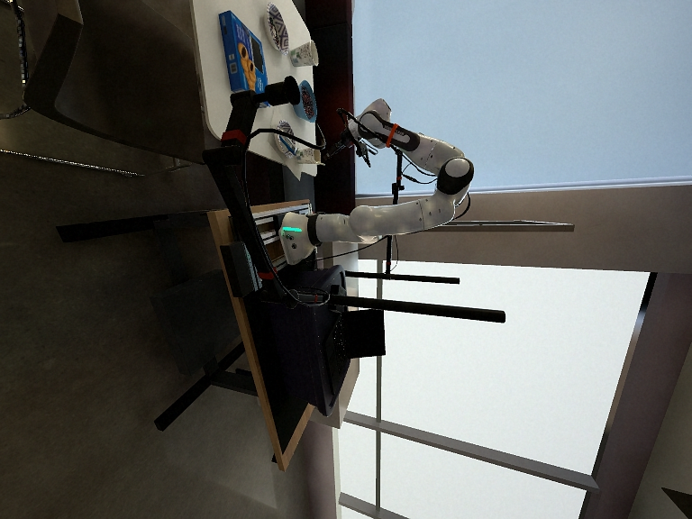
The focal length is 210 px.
### Taking 570 millimeters as the threshold, is the storage tub lid at [323, 319] beyond it from the camera?
yes

### How far does the black rectangular panel at [360, 331] lie from the point of view of this shot (mm)?
The black rectangular panel at [360, 331] sits 1070 millimeters from the camera.

### Has the chair at [104, 47] got more than 400 millimeters of space between it and the camera?
yes

### From this vantage point, how far off is the paper cup at [310, 56] (mm)?
In this image, the depth of the paper cup at [310, 56] is roughly 976 millimeters.

### Estimate depth: point [159, 232]. In mm, please.
The depth of point [159, 232] is 1114 millimeters.

